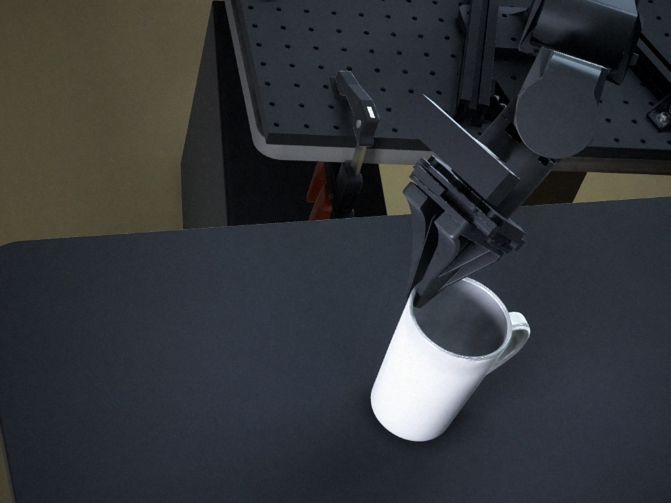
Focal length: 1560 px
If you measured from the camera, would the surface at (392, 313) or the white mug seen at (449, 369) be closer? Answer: The white mug seen at (449, 369)
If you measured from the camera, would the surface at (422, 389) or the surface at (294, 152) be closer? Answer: The surface at (422, 389)
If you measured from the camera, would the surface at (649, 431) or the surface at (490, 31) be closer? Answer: The surface at (649, 431)
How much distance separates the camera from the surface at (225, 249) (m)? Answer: About 1.38 m
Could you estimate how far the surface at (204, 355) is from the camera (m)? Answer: About 1.30 m
